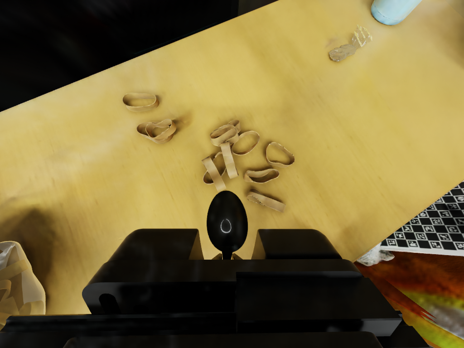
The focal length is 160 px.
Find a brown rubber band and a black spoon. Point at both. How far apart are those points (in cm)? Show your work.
Brown rubber band: pixel (128, 95), depth ≈ 25.7 cm
Black spoon: pixel (225, 205), depth ≈ 14.0 cm
Difference across the image ≈ 21.6 cm
Depth difference = 25.7 − 14.0 = 11.7 cm
Total distance = √(difference across the image² + depth difference²) = √(21.6² + 11.7²) = 24.6 cm
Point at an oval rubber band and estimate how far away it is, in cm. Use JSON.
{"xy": [242, 153], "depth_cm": 24.9}
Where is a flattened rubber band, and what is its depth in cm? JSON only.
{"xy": [210, 169], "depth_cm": 23.0}
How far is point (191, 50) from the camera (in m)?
0.291
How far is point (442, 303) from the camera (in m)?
0.349
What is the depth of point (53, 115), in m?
0.254
